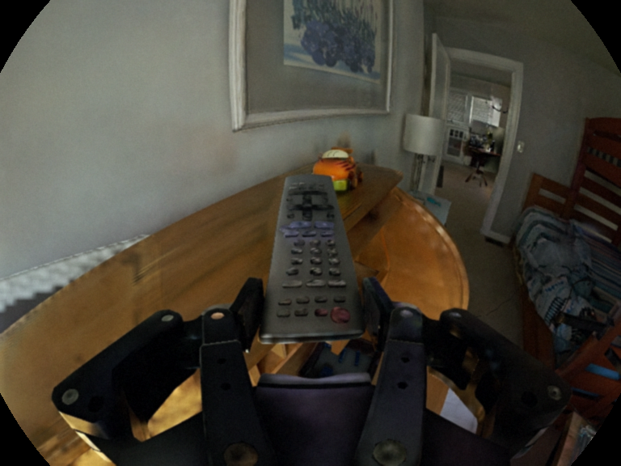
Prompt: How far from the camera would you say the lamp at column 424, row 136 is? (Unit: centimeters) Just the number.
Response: 124.8

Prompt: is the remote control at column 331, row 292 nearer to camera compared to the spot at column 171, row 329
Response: no

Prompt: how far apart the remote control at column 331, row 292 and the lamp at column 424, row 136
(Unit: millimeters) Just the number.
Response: 1444

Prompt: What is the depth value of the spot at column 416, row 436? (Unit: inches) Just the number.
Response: 1.2

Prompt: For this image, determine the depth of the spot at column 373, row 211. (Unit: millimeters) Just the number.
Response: 451

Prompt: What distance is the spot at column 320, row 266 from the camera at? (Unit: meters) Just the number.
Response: 0.137

